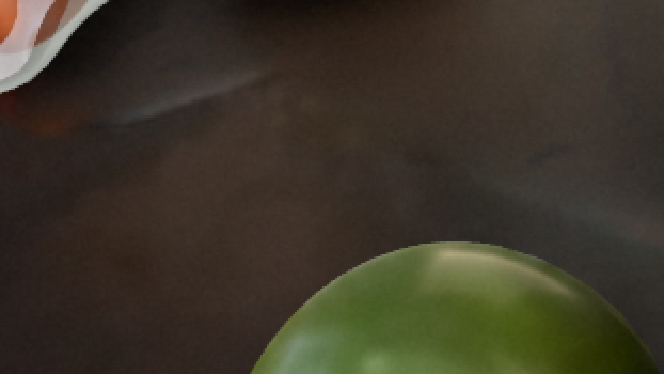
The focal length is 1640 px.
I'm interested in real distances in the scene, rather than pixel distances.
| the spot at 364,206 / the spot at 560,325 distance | 9.1 centimetres |
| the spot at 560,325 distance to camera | 14.7 centimetres |
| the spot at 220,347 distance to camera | 21.7 centimetres |
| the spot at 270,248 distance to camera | 23.2 centimetres |
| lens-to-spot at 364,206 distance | 23.6 centimetres |
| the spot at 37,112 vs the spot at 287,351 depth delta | 12.7 centimetres |
